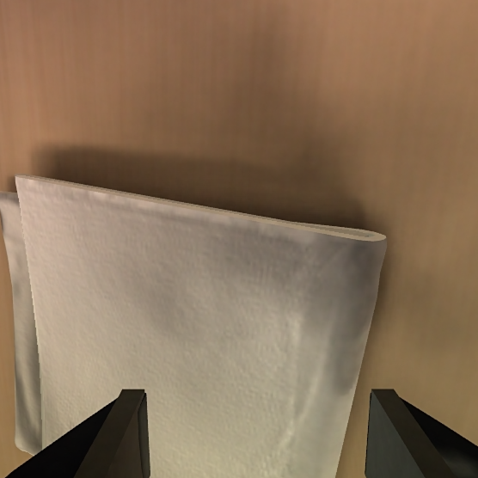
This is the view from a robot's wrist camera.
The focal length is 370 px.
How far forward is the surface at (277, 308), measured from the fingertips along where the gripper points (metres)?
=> 0.017m
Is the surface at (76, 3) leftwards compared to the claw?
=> yes
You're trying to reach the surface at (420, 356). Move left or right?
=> right
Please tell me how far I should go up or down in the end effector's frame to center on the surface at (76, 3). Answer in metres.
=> up: 0.136m
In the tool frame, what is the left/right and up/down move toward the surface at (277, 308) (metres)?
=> right: 0.007m, up: 0.028m
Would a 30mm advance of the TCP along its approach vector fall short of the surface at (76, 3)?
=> yes
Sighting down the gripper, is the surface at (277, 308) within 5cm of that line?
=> yes
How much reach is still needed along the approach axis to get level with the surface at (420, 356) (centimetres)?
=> 2.5cm
